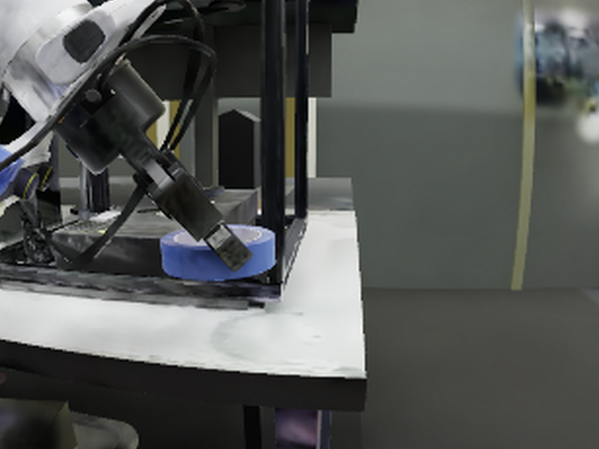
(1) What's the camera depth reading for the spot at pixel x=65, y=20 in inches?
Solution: About 10.5 inches
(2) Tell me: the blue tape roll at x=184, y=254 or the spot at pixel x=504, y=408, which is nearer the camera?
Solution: The blue tape roll at x=184, y=254
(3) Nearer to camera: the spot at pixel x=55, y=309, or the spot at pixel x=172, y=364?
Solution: The spot at pixel x=172, y=364
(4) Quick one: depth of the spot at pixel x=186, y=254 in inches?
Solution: About 14.5 inches
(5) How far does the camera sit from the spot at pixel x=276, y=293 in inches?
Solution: About 18.8 inches
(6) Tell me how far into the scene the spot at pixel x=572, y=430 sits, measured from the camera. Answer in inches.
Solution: About 58.1 inches
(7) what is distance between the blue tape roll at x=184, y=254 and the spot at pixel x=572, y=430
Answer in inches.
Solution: About 69.4 inches
